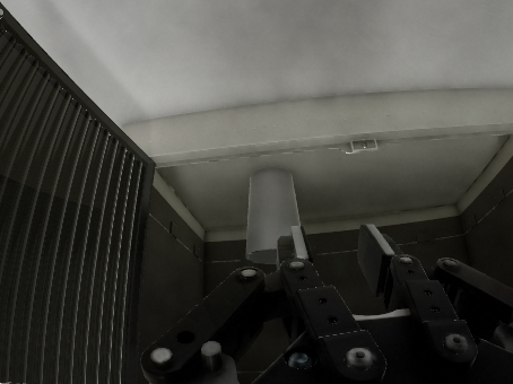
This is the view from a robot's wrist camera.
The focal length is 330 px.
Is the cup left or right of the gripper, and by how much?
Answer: left by 28 mm
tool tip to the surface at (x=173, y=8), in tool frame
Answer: left by 97 mm, up by 139 mm and forward by 77 mm
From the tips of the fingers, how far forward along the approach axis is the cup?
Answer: approximately 176 mm
